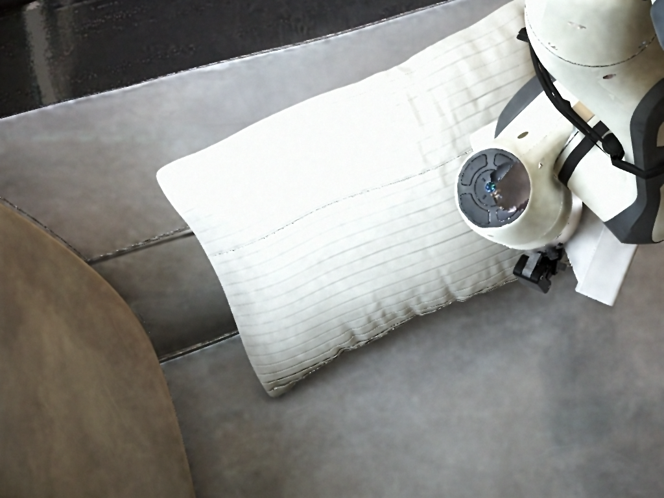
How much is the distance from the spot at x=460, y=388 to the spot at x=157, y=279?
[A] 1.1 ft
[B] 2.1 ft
[A] 1.1 ft
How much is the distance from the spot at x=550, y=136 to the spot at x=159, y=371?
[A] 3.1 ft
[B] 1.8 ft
[B] 1.8 ft
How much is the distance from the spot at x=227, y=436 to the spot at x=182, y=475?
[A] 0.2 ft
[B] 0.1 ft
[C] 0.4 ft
[C] 0.4 ft
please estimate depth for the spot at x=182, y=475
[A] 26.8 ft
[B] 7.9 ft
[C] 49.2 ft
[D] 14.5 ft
[B] 7.9 ft
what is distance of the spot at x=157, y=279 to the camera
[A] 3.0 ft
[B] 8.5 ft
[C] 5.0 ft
[B] 8.5 ft
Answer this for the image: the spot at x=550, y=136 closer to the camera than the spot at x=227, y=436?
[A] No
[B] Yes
[B] Yes
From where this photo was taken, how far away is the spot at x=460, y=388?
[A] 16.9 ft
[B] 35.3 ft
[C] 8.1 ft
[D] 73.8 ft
[C] 8.1 ft
